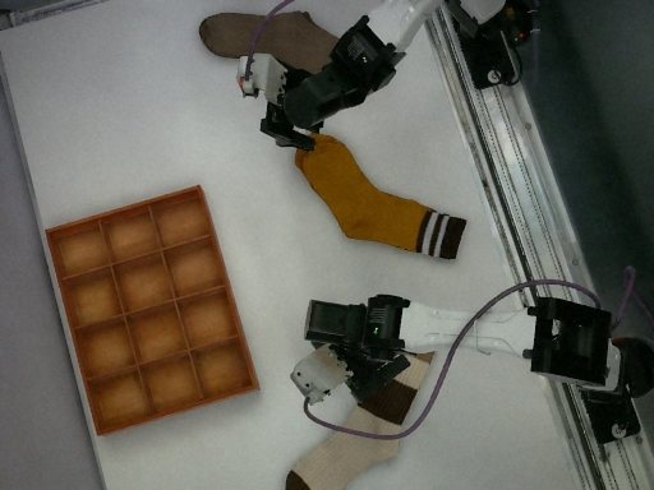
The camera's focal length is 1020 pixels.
* **the point at 480,44 distance to camera:** 6 feet
* **the point at 592,69 observed depth:** 6 feet
* **estimated depth of the mustard yellow sock at 365,213:** 6 feet
* **depth of the brown wooden box at 134,271:** 5 feet
